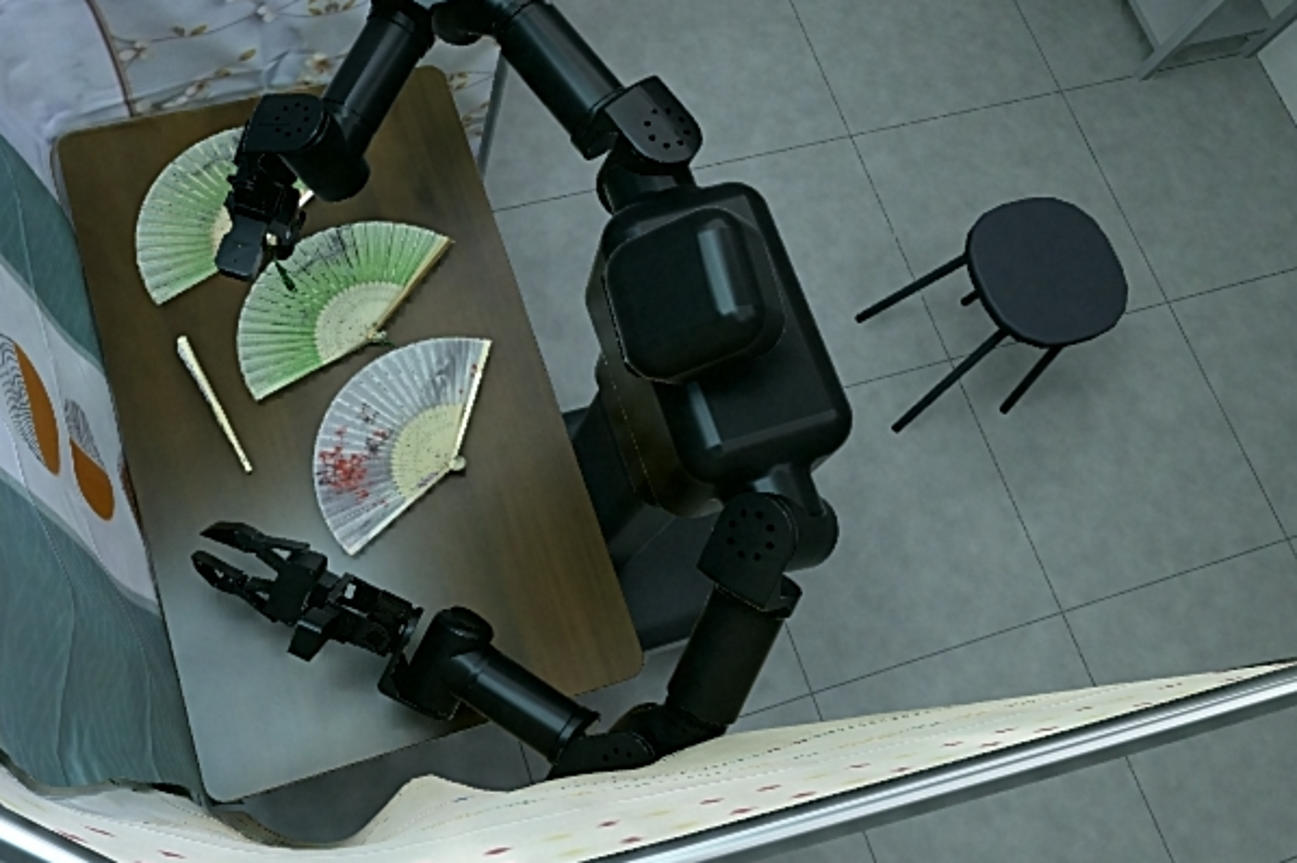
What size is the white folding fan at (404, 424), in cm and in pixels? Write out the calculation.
Real size ≈ 30.7 cm
Endpoints: (317, 494), (485, 360)
Size in pixels = √((485 − 317)² + (494 − 360)²) = 215 px
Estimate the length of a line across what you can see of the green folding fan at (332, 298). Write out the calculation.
Real size ≈ 32.0 cm
Endpoints: (236, 336), (442, 255)
Size in pixels = √((442 − 236)² + (336 − 255)²) = 221 px
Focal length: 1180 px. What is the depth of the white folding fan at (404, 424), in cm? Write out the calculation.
Depth = focal length × real size ÷ size in pixels = 1180 × 30.7 ÷ 215 = 168.5 cm
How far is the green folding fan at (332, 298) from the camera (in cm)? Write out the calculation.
Depth = focal length × real size ÷ size in pixels = 1180 × 32.0 ÷ 221 = 170.9 cm
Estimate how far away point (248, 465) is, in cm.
160.2
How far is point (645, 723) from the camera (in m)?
1.324
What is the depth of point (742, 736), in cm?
123.0
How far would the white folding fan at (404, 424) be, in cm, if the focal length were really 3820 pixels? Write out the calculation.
Depth = focal length × real size ÷ size in pixels = 3820 × 30.7 ÷ 215 = 545.5 cm
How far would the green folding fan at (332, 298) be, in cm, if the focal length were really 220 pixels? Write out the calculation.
Depth = focal length × real size ÷ size in pixels = 220 × 32.0 ÷ 221 = 31.9 cm
